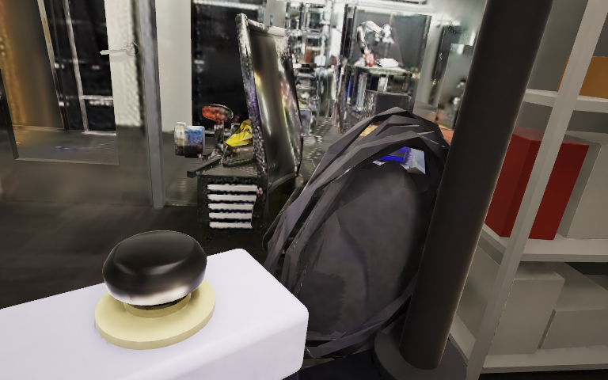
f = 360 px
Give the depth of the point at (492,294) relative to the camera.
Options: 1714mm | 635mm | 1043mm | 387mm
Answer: 1043mm
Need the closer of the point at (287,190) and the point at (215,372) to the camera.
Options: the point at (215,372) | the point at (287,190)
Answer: the point at (215,372)
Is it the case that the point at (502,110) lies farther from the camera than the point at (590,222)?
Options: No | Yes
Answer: No
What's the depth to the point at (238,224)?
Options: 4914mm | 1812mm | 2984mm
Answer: 1812mm
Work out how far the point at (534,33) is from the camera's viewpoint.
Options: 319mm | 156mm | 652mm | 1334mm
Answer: 156mm
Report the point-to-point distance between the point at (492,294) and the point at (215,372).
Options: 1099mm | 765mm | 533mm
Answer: 1099mm
